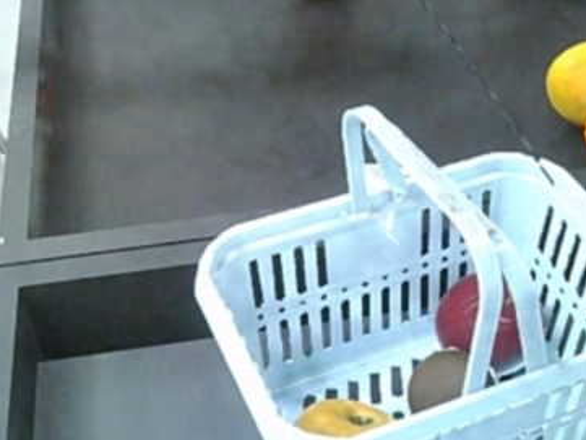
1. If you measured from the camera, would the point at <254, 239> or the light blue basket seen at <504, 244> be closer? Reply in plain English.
Of the point at <254, 239> and the light blue basket seen at <504, 244>, the lower depth value goes to the light blue basket seen at <504, 244>.
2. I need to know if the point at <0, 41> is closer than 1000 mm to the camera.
Nope
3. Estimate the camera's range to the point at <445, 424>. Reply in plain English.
The point at <445, 424> appears at a camera distance of 539 mm.
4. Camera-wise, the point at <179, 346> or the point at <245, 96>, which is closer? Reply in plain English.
In this photo, of the point at <179, 346> and the point at <245, 96>, the one closer to the camera is the point at <179, 346>.
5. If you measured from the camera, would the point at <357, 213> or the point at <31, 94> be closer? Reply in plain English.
Comparing the point at <357, 213> and the point at <31, 94>, the smaller distance from the camera belongs to the point at <357, 213>.
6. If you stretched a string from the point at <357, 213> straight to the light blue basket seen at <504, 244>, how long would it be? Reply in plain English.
The actual distance between the point at <357, 213> and the light blue basket seen at <504, 244> is close to 193 mm.
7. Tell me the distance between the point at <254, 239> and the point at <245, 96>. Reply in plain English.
distance from the point at <254, 239> to the point at <245, 96> is roughly 413 mm
